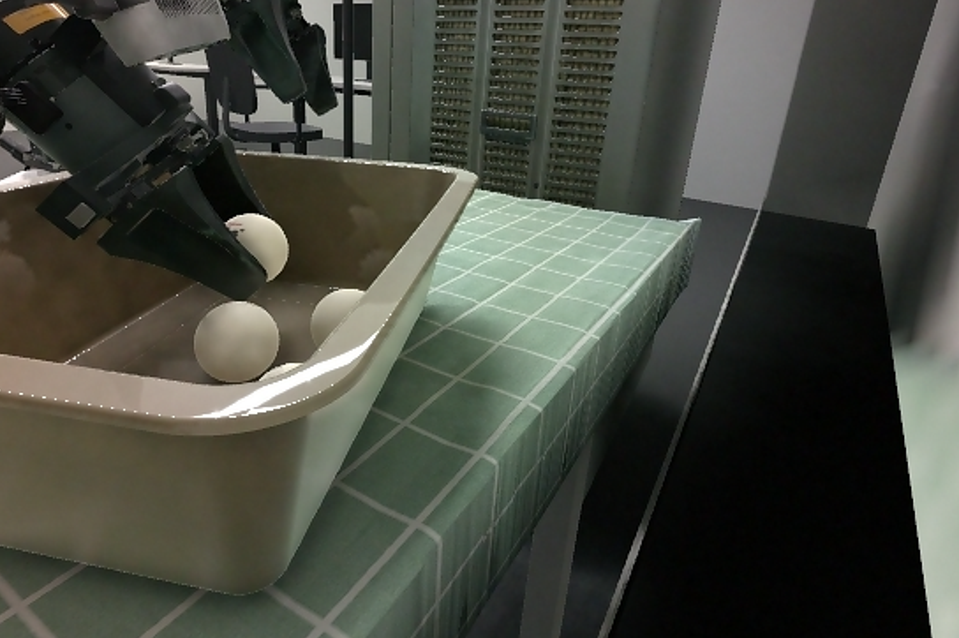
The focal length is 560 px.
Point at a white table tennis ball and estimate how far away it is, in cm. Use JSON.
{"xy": [256, 242], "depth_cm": 29.7}
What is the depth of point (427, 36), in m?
0.922
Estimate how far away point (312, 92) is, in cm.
49.0
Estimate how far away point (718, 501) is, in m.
1.240
